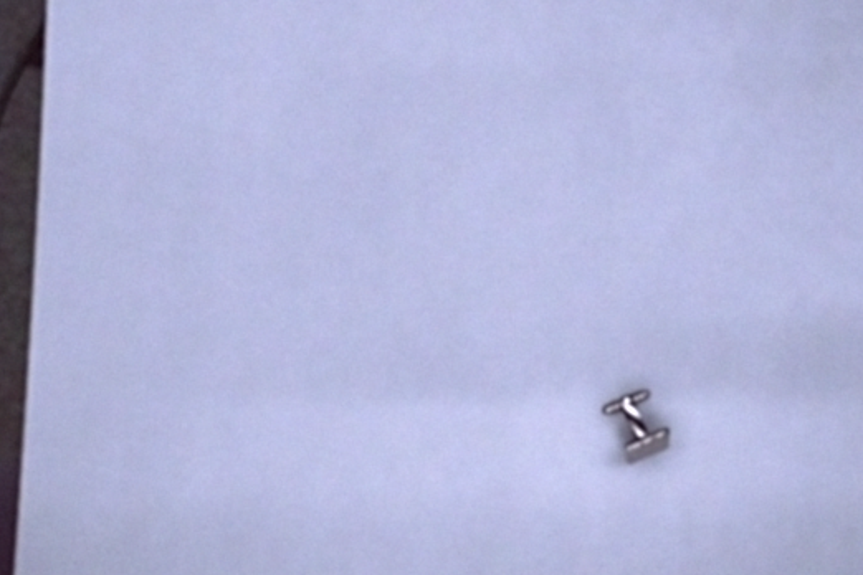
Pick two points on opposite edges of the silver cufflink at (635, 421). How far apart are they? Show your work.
Real span ≈ 2.2 cm
Edges: (623, 396), (652, 455)
Apparent span = √((652 - 623)² + (455 - 396)²) = 66 px
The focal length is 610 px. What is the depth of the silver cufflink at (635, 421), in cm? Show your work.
Depth = focal length × real span / apparent span = 610 × 2.2 / 66 = 20.3 cm
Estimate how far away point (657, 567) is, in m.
0.204
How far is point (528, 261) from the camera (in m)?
0.213
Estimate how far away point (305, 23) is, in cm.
22.2
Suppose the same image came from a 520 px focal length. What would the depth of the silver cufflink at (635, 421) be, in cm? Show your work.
Depth = focal length × real span / apparent span = 520 × 2.2 / 66 = 17.3 cm
